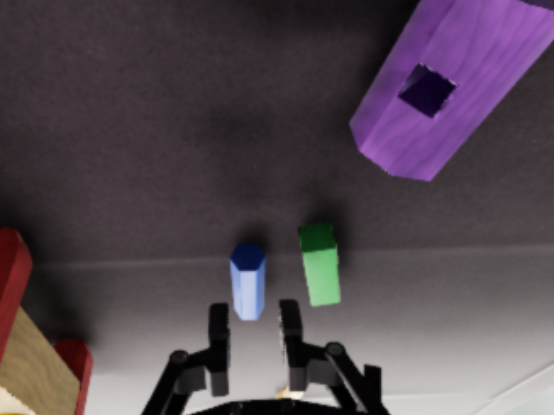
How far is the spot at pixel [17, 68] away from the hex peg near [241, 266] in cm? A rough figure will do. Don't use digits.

Twelve centimetres

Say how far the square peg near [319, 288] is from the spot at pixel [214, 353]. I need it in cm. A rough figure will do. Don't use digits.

Seven centimetres

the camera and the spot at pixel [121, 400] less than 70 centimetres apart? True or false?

True

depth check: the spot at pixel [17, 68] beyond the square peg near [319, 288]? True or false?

False

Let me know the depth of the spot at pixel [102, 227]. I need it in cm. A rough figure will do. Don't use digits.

Eighteen centimetres

